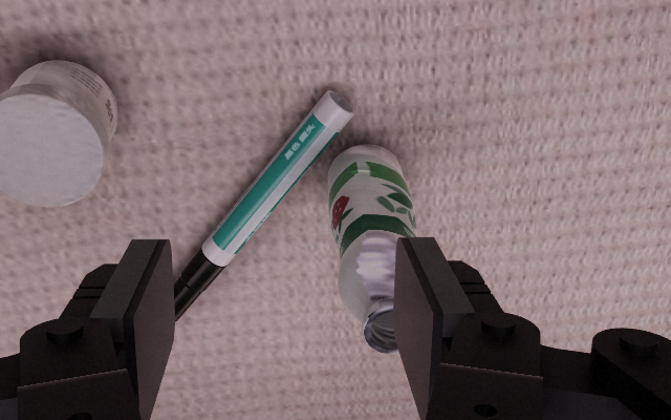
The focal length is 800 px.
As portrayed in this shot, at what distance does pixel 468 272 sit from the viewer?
0.15m

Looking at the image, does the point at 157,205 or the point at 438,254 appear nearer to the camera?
the point at 438,254

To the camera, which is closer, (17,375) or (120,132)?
(17,375)

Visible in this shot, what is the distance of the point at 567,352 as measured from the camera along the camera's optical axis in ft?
0.39

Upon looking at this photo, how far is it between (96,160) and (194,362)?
0.516 feet

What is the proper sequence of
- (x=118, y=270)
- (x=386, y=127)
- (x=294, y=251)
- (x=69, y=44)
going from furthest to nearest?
(x=294, y=251), (x=386, y=127), (x=69, y=44), (x=118, y=270)

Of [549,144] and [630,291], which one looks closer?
[549,144]

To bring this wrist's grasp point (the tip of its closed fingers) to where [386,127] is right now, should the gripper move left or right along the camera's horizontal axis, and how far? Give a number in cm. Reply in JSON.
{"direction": "right", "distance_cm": 3.4}

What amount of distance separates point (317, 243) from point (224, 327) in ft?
0.24

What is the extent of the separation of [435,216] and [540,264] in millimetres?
65

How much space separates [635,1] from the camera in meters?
0.35

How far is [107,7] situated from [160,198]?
94mm

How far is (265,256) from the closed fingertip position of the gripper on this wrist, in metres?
0.26

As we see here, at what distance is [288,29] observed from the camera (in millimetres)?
350

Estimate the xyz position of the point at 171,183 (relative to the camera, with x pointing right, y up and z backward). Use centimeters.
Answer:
(-7.9, 1.3, -38.5)

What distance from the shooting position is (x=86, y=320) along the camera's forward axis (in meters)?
0.12

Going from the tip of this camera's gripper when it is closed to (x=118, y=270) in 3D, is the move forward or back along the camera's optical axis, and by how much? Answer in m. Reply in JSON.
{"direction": "back", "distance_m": 0.018}

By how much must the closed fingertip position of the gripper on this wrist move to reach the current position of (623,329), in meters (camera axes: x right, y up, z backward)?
(0.051, -0.001, 0.039)

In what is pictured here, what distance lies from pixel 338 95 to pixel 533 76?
0.09 metres

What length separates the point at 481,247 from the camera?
41.4cm

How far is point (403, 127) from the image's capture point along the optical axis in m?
0.38

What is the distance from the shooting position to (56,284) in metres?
0.41

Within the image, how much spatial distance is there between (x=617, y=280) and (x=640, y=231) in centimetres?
3.2

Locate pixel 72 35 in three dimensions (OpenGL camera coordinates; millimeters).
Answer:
(-113, 75, -346)

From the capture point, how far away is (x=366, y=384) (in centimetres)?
45.7

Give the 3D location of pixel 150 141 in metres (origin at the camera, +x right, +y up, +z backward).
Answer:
(-0.086, 0.032, -0.373)

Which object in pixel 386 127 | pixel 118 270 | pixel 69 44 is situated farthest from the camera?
pixel 386 127
